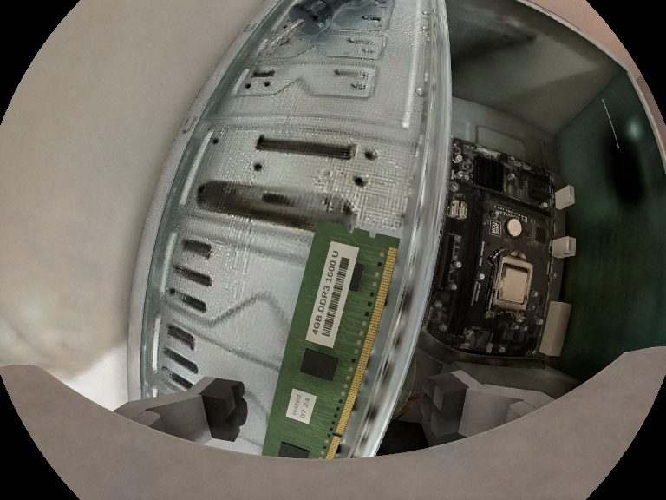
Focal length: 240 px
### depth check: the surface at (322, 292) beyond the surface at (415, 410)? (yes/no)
No.

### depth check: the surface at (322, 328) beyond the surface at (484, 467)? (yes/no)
Yes.

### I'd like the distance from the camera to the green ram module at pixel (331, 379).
79 mm.

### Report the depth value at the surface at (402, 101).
91 mm.

